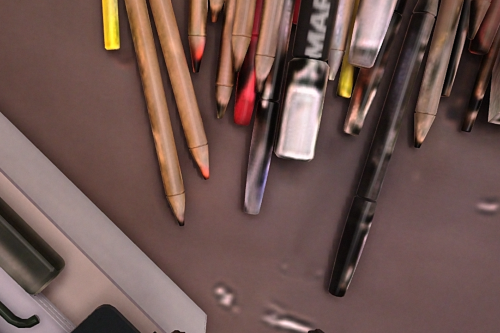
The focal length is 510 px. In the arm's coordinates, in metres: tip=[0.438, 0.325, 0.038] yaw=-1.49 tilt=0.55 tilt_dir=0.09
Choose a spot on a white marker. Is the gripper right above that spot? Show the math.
White marker: at (375, 8)
Spot straight below the gripper: (235, 217)
Error right in the image ~ 0.054 m
Error up in the image ~ 0.089 m
Image right, in the arm's axes = (cos(yaw), sin(yaw)) = (cos(-1.49), sin(-1.49)) = (0.081, -0.997)
Image up, in the arm's axes = (-sin(yaw), cos(yaw)) = (0.997, 0.081)
Move = error right * image right + error up * image up = 0.054 * (0.081, -0.997) + 0.089 * (0.997, 0.081) = (0.093, -0.047) m
New position = tip + move = (0.438, 0.325) + (0.093, -0.047) = (0.531, 0.278) m
Length of the move = sqrt(0.093**2 + (-0.047)**2) = 0.104 m
Lined up (within 0.02 m)? 0.104 >= 0.02, so no
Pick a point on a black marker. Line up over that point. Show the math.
Black marker: at (323, 1)
Spot straight below the gripper: (235, 217)
Error right in the image ~ 0.034 m
Error up in the image ~ 0.092 m
Image right, in the arm's axes = (cos(yaw), sin(yaw)) = (cos(-1.49), sin(-1.49)) = (0.081, -0.997)
Image up, in the arm's axes = (-sin(yaw), cos(yaw)) = (0.997, 0.081)
Move = error right * image right + error up * image up = 0.034 * (0.081, -0.997) + 0.092 * (0.997, 0.081) = (0.094, -0.026) m
New position = tip + move = (0.438, 0.325) + (0.094, -0.026) = (0.532, 0.299) m
Length of the move = sqrt(0.094**2 + (-0.026)**2) = 0.098 m
Lined up to begin with (within 0.02 m)? 0.098 >= 0.02, so no
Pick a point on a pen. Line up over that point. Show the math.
Pen: at (408, 76)
Spot straight below the gripper: (235, 217)
Error right in the image ~ 0.072 m
Error up in the image ~ 0.063 m
Image right, in the arm's axes = (cos(yaw), sin(yaw)) = (cos(-1.49), sin(-1.49)) = (0.081, -0.997)
Image up, in the arm's axes = (-sin(yaw), cos(yaw)) = (0.997, 0.081)
Move = error right * image right + error up * image up = 0.072 * (0.081, -0.997) + 0.063 * (0.997, 0.081) = (0.069, -0.067) m
New position = tip + move = (0.438, 0.325) + (0.069, -0.067) = (0.507, 0.258) m
Length of the move = sqrt(0.069**2 + (-0.067)**2) = 0.096 m
Lined up to begin with (within 0.02 m)? 0.096 >= 0.02, so no
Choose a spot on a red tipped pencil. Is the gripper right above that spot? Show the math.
Red tipped pencil: at (180, 83)
Spot straight below the gripper: (235, 217)
Error right in the image ~ -0.024 m
Error up in the image ~ 0.061 m
Image right, in the arm's axes = (cos(yaw), sin(yaw)) = (cos(-1.49), sin(-1.49)) = (0.081, -0.997)
Image up, in the arm's axes = (-sin(yaw), cos(yaw)) = (0.997, 0.081)
Move = error right * image right + error up * image up = -0.024 * (0.081, -0.997) + 0.061 * (0.997, 0.081) = (0.059, 0.029) m
New position = tip + move = (0.438, 0.325) + (0.059, 0.029) = (0.497, 0.354) m
Length of the move = sqrt(0.059**2 + 0.029**2) = 0.066 m
Lined up (within 0.02 m)? 0.066 >= 0.02, so no
